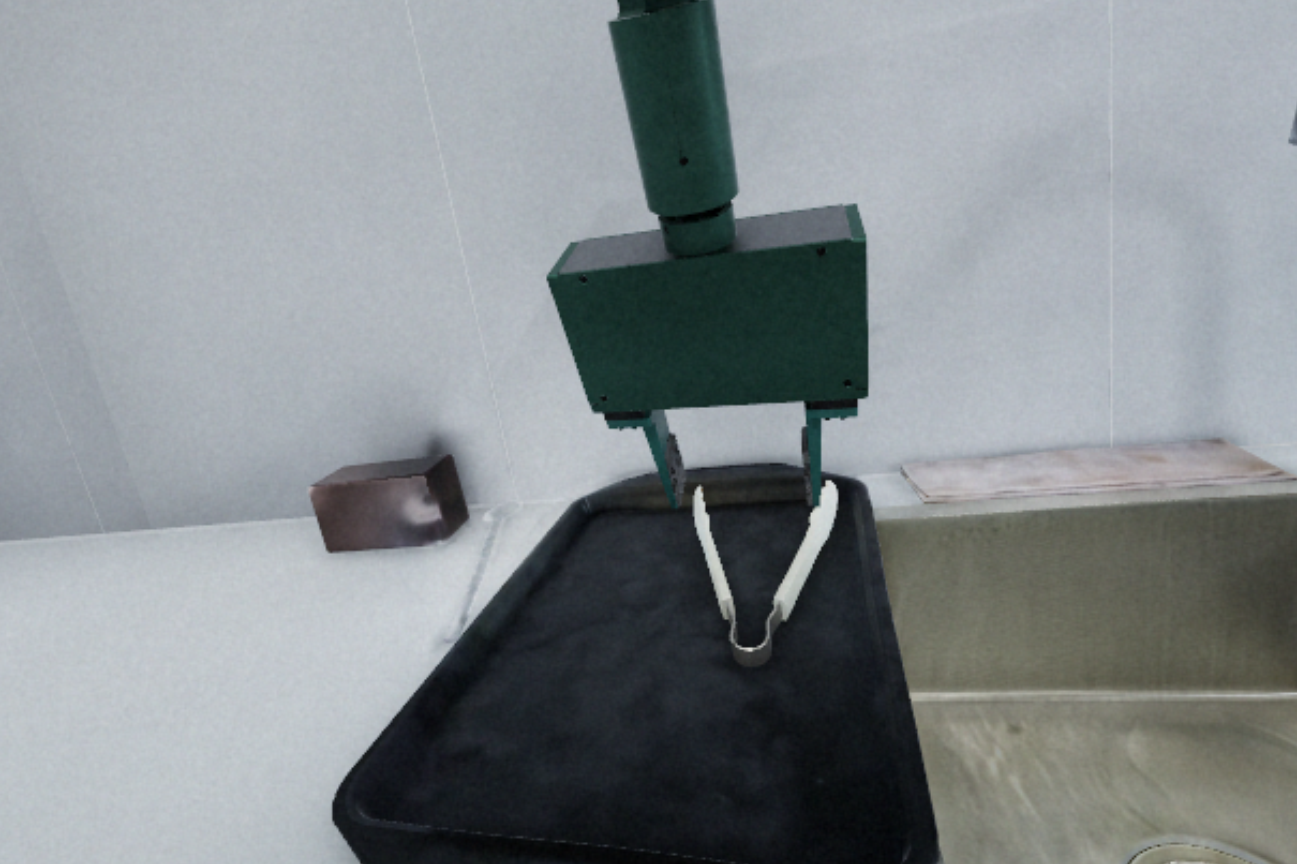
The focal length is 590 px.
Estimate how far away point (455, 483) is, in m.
0.633
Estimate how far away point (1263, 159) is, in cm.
48.3
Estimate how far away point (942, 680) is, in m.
0.533
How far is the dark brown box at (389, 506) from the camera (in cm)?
61.7
